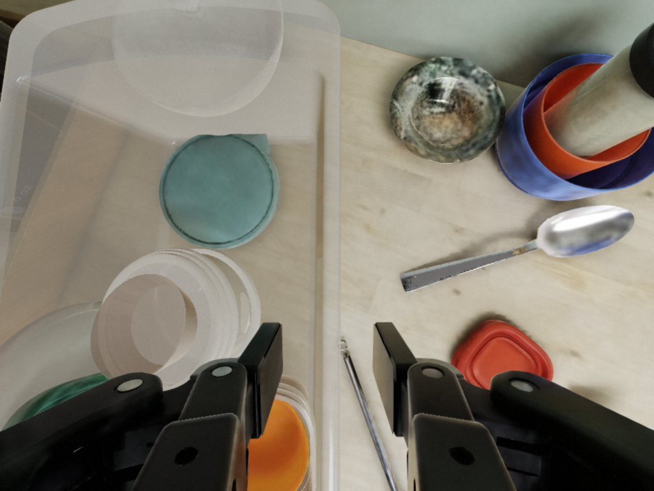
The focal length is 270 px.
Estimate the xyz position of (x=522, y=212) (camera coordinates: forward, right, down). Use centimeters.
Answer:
(24.0, 17.3, -2.9)

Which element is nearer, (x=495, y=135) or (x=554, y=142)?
(x=554, y=142)

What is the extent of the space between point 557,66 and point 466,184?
104 mm

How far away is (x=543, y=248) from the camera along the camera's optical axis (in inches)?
9.01

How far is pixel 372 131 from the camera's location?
0.255 metres

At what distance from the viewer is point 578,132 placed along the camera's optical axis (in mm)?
179

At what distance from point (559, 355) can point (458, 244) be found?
0.122 m

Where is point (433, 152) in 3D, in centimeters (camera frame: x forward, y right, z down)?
(22.6, 8.9, -7.8)

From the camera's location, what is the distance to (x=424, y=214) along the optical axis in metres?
0.244

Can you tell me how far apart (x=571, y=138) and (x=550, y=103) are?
71 millimetres

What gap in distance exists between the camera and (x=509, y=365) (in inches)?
8.66

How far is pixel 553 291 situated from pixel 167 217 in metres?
0.344

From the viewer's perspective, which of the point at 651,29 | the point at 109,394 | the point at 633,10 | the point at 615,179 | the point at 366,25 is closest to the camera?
the point at 109,394

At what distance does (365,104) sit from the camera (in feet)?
0.849

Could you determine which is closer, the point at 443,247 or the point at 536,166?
the point at 536,166

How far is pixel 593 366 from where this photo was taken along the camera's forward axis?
0.734 feet

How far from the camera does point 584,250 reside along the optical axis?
22.2 centimetres
